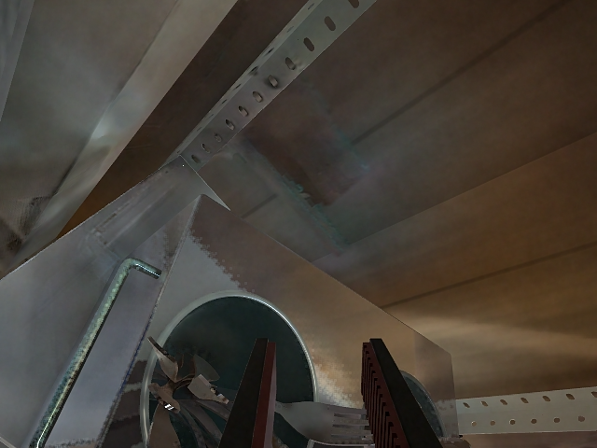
The cutlery holder box near (171, 270) and the spot at pixel (595, 108) differ in depth, and the closer of them is the cutlery holder box near (171, 270).
Seen from the camera, of the utensils near (225, 413) and the spot at pixel (495, 20) the further one is the spot at pixel (495, 20).
In this image, the depth of the spot at pixel (498, 245) is roughly 38.7 centimeters.
Measured from the camera, the farther of the metal utensil near (205, 376) and the spot at pixel (176, 90) is the spot at pixel (176, 90).
A straight line from the spot at pixel (365, 218) to the fork near (320, 429) would be 24.1 centimeters long.
The actual distance between the cutlery holder box near (171, 270) and the utensils near (225, 413) is close to 9.9 centimeters.
The distance between the lens and the fork near (320, 429) is 24.0 centimeters.
